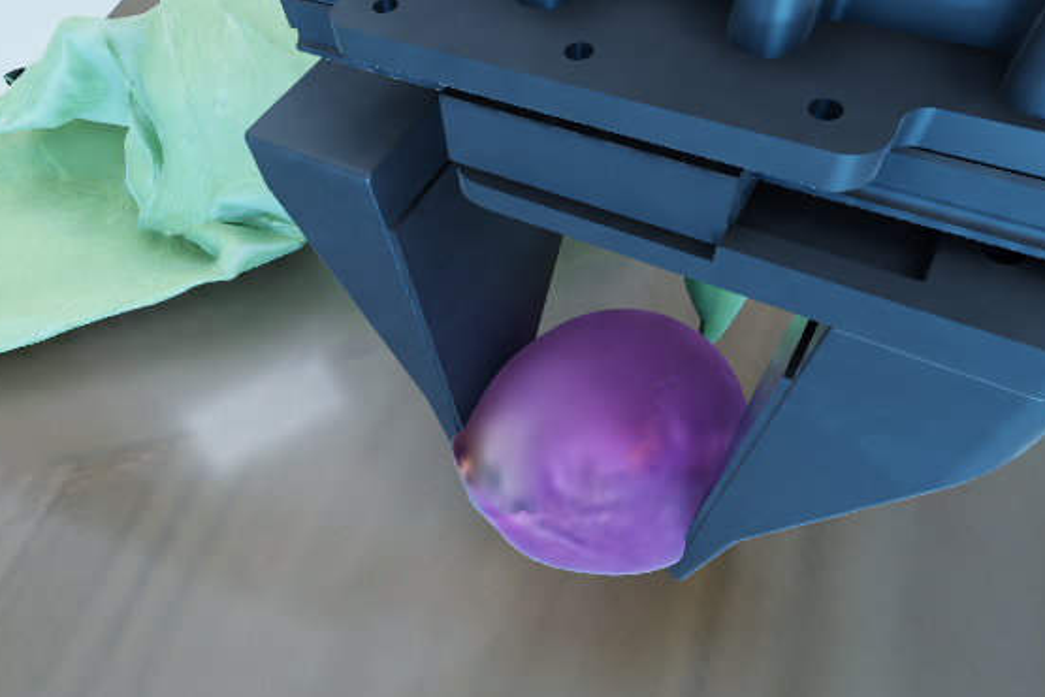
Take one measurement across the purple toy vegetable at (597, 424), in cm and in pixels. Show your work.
Physical size ≈ 4.8 cm
Opposite edges: (539, 561), (647, 310)
Size in the image = √((647 − 539)² + (561 − 310)²) = 273 px
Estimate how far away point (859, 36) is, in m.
0.055
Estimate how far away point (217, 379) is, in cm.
20.4
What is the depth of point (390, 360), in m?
0.203
